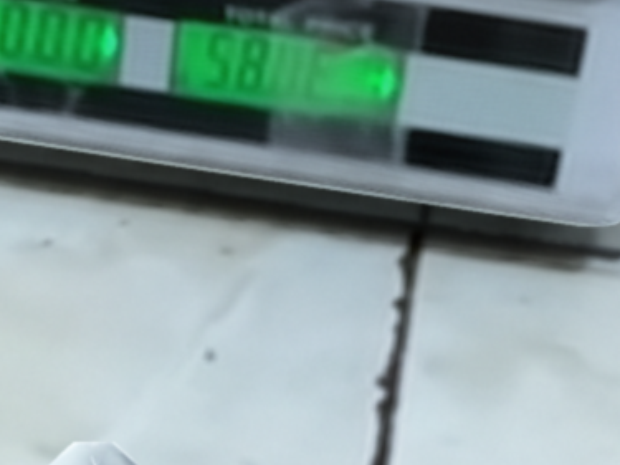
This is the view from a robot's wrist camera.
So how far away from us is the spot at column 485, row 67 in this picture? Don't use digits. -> forty-one centimetres
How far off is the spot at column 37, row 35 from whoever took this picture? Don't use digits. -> forty-two centimetres
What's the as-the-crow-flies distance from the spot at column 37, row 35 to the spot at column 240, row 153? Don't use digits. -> six centimetres
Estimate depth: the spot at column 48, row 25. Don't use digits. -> forty-two centimetres
